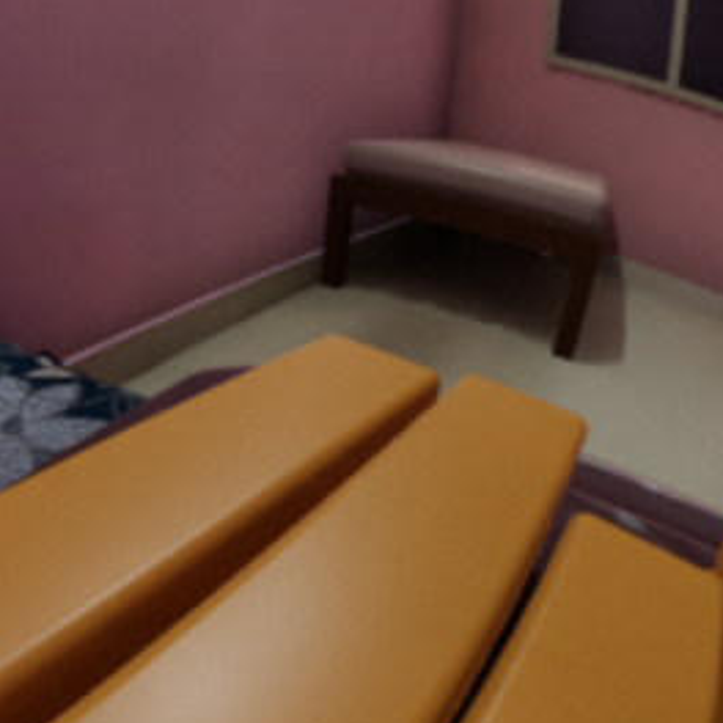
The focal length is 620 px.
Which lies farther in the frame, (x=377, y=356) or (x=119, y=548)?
(x=377, y=356)

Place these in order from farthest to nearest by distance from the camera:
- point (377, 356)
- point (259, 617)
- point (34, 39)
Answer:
point (34, 39) > point (377, 356) > point (259, 617)

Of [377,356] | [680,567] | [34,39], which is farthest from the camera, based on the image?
[34,39]

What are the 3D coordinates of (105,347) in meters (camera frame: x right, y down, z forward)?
(-0.478, -0.035, 1.101)

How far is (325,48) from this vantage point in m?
1.63

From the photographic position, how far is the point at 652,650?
7.2 cm

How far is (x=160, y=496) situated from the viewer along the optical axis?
8.4cm

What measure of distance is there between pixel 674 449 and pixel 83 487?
4.867ft

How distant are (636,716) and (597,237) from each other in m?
1.67

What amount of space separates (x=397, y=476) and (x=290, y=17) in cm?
160.6

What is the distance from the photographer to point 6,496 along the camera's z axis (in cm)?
7.7

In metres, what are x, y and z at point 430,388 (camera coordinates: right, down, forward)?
(0.015, 0.006, 0.136)

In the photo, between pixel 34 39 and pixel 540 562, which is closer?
pixel 540 562

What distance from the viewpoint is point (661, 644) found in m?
0.07

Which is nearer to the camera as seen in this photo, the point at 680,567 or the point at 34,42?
the point at 680,567

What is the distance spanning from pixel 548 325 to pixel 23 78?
1626mm

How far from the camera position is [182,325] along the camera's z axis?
1.32 meters

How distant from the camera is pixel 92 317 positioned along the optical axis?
3.519ft

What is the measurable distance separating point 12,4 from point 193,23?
17.64 inches

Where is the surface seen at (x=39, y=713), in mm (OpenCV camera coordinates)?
(-35, 40, 55)

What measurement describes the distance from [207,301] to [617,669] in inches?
54.67

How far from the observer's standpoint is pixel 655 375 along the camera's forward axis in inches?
69.01

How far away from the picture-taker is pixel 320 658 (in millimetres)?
63
